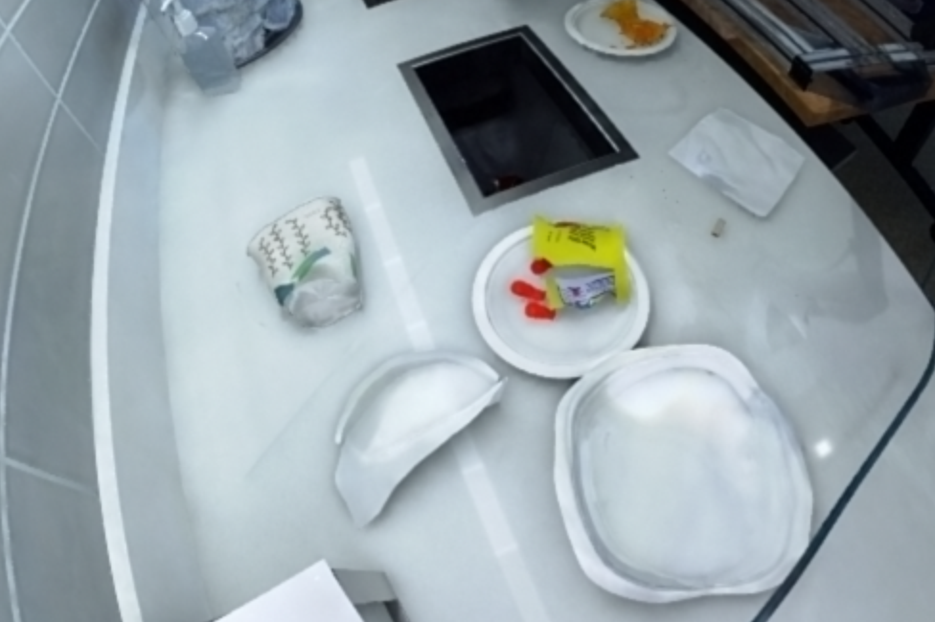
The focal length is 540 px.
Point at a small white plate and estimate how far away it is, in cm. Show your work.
Position in the image: (612, 333)
Endpoints: (473, 287), (645, 325)
Apparent span = √((645 − 473)² + (325 − 287)²) = 176 px
True span ≈ 14.9 cm
Depth = focal length × true span / apparent span = 540 × 14.9 / 176 = 45.7 cm
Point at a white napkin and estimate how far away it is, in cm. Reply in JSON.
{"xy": [769, 163], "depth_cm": 51.6}
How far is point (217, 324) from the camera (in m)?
0.497
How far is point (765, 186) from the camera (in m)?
0.505
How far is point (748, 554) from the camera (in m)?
0.360
